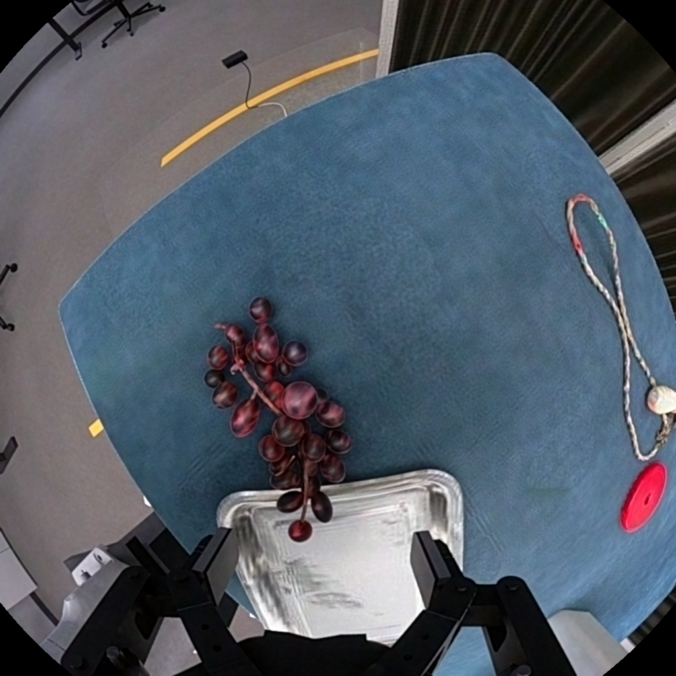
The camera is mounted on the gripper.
Projected onto the approach axis, the distance from the fingertips to the red disc at pixel (636, 486) comes to 67mm.
For the jaws to point directly at the red disc at pixel (636, 486), the camera frame direction is down.
In the tool frame, the cream toy hammer's up/down displacement from the approach line is 33mm up.
The forward distance from the fingertips along the gripper's pointing direction to the cord at pixel (623, 333) is 72mm.
